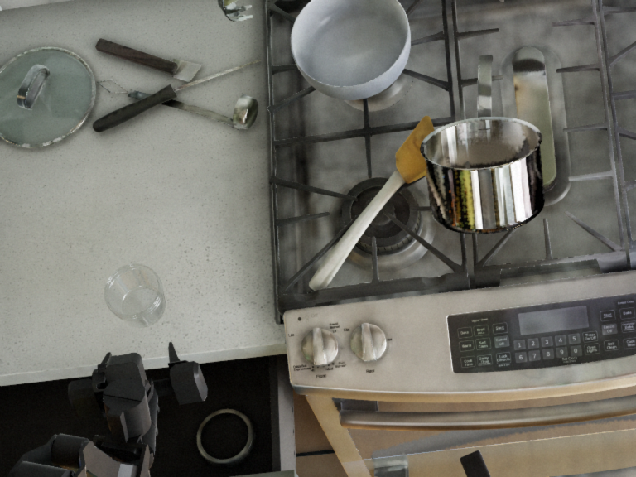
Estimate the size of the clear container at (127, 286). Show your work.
True size ≈ 9.4 cm
Edge pixels: (118, 269), (154, 323)
Size in the image = √((154 − 118)² + (323 − 269)²) = 65 px
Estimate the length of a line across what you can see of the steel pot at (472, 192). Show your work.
True size ≈ 16.8 cm
Edge pixels: (422, 155), (541, 135)
Size in the image = √((541 − 422)² + (155 − 135)²) = 121 px
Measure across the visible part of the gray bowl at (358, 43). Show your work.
True size ≈ 18.0 cm
Edge pixels: (291, 50), (409, 50)
Size in the image = 409 − 291 = 118 px
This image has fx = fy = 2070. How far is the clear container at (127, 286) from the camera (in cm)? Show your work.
Depth = focal length × true size / size in the image = 2070 × 9.4 / 65 = 299.4 cm
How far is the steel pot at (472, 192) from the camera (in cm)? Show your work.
Depth = focal length × true size / size in the image = 2070 × 16.8 / 121 = 287.4 cm
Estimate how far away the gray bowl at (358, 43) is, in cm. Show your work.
Depth = focal length × true size / size in the image = 2070 × 18.0 / 118 = 315.8 cm
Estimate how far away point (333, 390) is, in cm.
290.6
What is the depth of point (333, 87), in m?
2.98
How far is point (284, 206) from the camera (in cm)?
301.7
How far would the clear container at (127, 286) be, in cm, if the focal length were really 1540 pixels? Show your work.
Depth = focal length × true size / size in the image = 1540 × 9.4 / 65 = 222.7 cm
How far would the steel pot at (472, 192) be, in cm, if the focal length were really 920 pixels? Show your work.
Depth = focal length × true size / size in the image = 920 × 16.8 / 121 = 127.7 cm
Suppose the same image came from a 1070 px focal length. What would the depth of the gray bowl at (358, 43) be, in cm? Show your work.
Depth = focal length × true size / size in the image = 1070 × 18.0 / 118 = 163.2 cm
